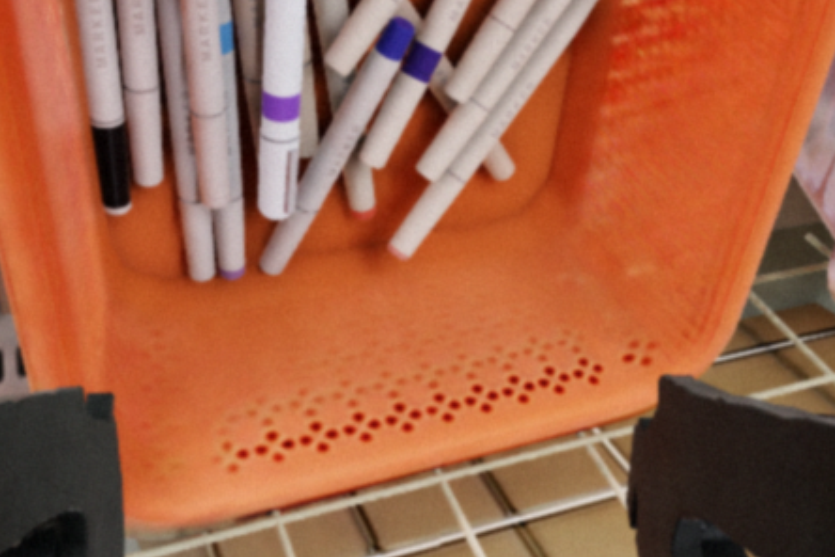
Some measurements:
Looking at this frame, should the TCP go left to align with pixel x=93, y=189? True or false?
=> true
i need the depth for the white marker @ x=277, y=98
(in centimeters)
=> 33.2 cm
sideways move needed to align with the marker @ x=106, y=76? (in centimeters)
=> left by 9.1 cm
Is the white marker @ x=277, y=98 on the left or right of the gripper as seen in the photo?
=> left
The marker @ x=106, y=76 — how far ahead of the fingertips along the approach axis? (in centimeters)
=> 24.3 cm
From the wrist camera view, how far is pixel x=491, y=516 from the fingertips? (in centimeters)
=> 34.1 cm
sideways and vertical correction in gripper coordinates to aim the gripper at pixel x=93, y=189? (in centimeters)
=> left by 10.1 cm / down by 3.4 cm
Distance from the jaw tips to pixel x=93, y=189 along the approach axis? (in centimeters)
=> 25.4 cm
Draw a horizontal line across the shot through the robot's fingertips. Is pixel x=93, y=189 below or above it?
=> above
